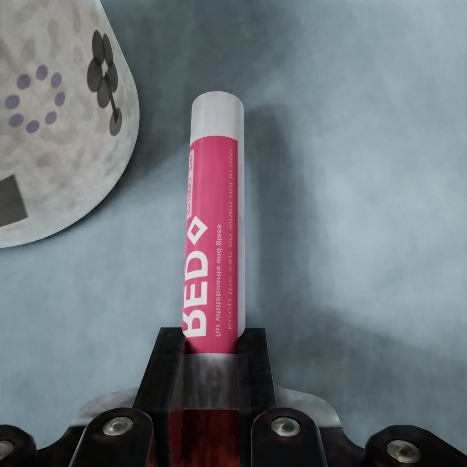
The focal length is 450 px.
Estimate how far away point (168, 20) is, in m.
0.184
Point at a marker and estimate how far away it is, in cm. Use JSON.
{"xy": [212, 161], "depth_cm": 12.9}
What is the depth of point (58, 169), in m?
0.129
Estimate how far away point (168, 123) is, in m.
0.171
